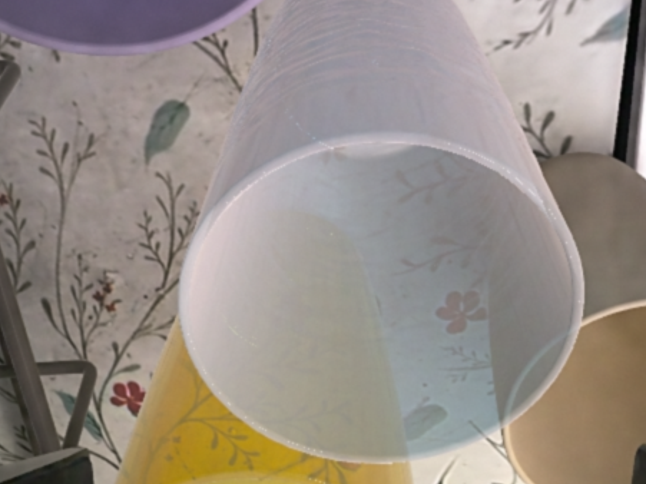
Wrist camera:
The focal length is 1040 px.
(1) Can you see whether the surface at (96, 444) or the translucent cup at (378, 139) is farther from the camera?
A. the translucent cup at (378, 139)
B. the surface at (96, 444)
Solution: B
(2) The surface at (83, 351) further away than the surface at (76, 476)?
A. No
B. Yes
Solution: B
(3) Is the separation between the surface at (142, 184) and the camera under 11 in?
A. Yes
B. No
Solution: B
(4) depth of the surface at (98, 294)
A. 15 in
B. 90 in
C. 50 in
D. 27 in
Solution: A
